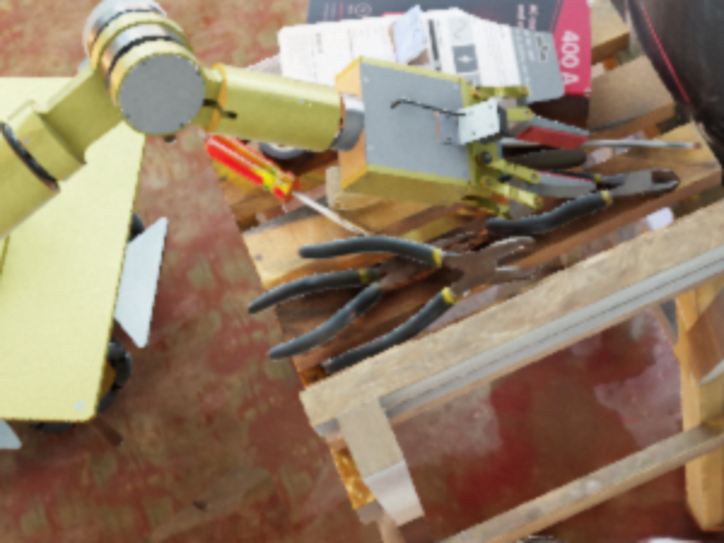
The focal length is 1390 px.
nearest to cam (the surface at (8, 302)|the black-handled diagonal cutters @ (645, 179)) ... the black-handled diagonal cutters @ (645, 179)
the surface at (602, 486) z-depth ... 1.49m
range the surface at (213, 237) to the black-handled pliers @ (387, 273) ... 0.99m
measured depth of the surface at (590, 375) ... 1.94m
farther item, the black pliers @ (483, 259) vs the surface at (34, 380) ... the surface at (34, 380)
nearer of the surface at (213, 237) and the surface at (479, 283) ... the surface at (479, 283)
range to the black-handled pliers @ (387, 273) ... 1.18m
